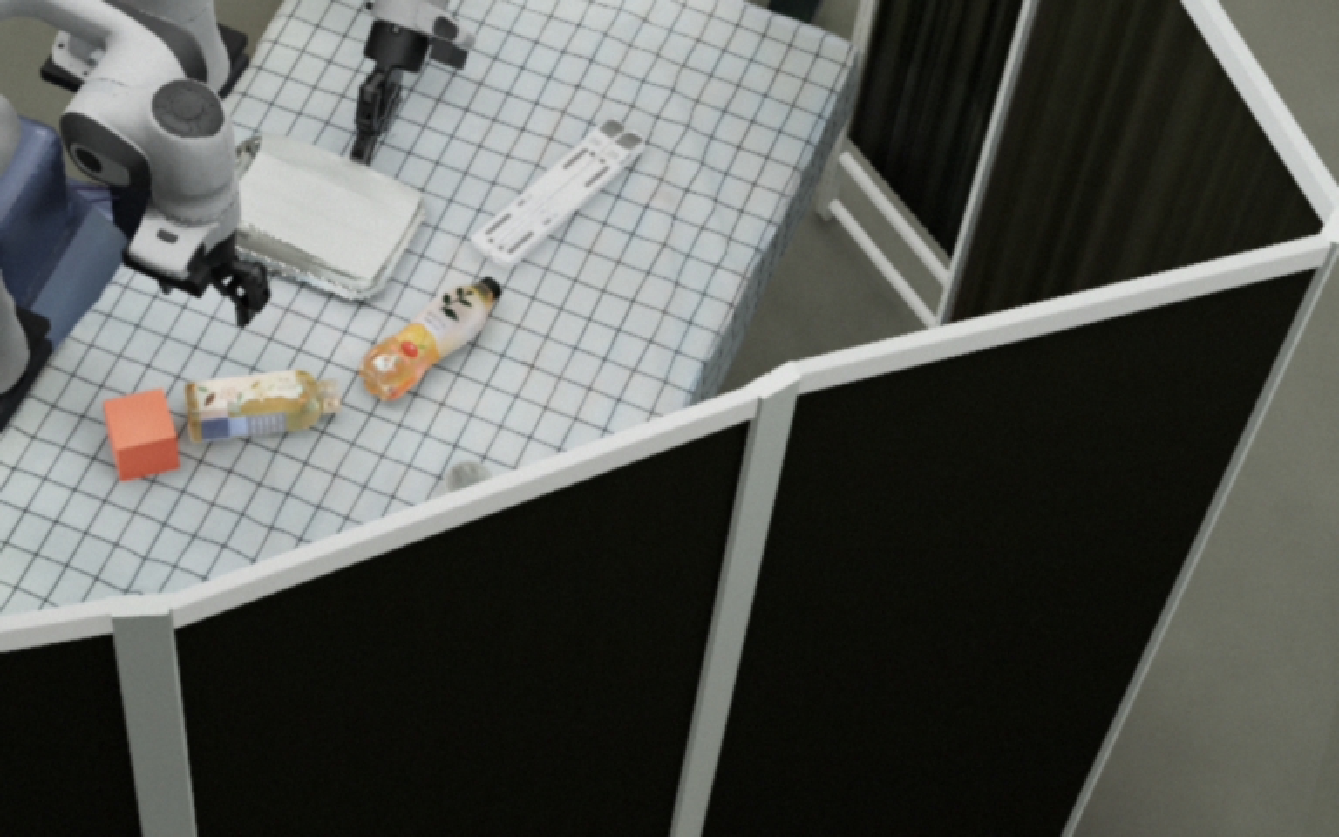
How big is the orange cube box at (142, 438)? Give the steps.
Actual span ~ 9.5 cm
Opposite edges: (132, 394), (150, 473)
Span in pixels = sqrt((150 - 132)**2 + (473 - 394)**2) = 81 px
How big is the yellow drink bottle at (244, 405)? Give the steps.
Actual span ~ 16.1 cm
Opposite edges: (186, 412), (324, 396)
Span in pixels = sqrt((324 - 186)**2 + (412 - 396)**2) = 139 px
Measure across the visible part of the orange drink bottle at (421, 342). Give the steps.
Actual span ~ 19.3 cm
Opposite edges: (366, 387), (488, 289)
Span in pixels = sqrt((488 - 366)**2 + (387 - 289)**2) = 156 px
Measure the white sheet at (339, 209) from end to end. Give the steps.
Actual span ~ 21.4 cm
Opposite edges: (251, 165), (398, 239)
Span in pixels = sqrt((398 - 251)**2 + (239 - 165)**2) = 165 px
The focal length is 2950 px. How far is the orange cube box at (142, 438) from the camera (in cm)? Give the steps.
Depth = focal length * actual span / span in pixels = 2950 * 9.5 / 81 = 346.0 cm
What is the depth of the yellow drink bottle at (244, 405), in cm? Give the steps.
Depth = focal length * actual span / span in pixels = 2950 * 16.1 / 139 = 341.7 cm
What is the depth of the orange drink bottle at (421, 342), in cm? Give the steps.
Depth = focal length * actual span / span in pixels = 2950 * 19.3 / 156 = 365.0 cm
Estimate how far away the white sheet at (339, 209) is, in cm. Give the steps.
Depth = focal length * actual span / span in pixels = 2950 * 21.4 / 165 = 382.6 cm
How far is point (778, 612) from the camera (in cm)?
269.3
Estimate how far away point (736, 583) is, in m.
2.584
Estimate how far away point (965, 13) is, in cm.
402.2
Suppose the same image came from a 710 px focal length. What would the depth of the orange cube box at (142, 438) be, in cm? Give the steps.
Depth = focal length * actual span / span in pixels = 710 * 9.5 / 81 = 83.3 cm
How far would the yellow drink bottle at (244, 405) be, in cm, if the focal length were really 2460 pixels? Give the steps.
Depth = focal length * actual span / span in pixels = 2460 * 16.1 / 139 = 284.9 cm
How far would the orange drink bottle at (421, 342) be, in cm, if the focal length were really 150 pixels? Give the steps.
Depth = focal length * actual span / span in pixels = 150 * 19.3 / 156 = 18.6 cm
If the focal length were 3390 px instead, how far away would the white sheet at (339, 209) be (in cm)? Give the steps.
Depth = focal length * actual span / span in pixels = 3390 * 21.4 / 165 = 439.7 cm
